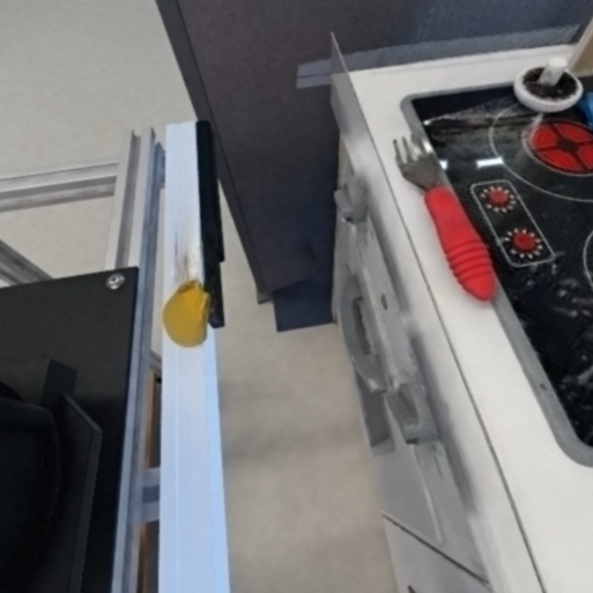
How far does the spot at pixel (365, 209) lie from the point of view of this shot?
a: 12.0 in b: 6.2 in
a
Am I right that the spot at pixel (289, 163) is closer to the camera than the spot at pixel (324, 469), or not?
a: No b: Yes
b
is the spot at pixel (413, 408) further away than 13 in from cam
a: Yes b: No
b
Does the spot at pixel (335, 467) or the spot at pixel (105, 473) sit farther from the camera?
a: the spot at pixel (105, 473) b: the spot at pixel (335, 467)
b
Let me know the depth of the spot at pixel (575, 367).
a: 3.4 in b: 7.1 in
b
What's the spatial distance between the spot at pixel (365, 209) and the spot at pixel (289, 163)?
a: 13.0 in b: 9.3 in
b
